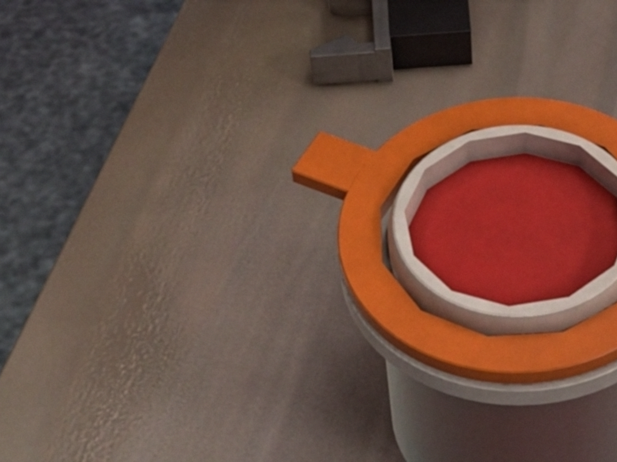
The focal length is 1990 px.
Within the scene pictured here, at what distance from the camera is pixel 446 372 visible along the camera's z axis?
36.7cm

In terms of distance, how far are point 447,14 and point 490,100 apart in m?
0.091

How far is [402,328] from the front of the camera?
1.213 ft

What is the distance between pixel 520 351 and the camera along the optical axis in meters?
0.364

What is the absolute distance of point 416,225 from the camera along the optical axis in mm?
388

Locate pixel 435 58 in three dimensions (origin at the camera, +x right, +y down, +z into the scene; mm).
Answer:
(32, -43, 494)

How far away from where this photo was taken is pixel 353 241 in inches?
15.13

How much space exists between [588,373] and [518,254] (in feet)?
0.097

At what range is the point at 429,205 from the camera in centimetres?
39.1

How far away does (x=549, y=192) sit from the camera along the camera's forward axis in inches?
15.36

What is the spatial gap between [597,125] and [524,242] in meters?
0.032

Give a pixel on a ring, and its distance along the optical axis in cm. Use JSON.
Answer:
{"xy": [571, 350], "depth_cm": 36.3}

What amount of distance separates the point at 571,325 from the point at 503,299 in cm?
1.5

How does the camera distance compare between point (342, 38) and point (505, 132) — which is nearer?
point (505, 132)

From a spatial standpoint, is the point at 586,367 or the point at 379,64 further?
the point at 379,64

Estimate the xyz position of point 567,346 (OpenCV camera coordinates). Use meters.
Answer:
(0.047, 0.021, 0.364)

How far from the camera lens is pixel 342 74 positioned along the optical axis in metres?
0.493
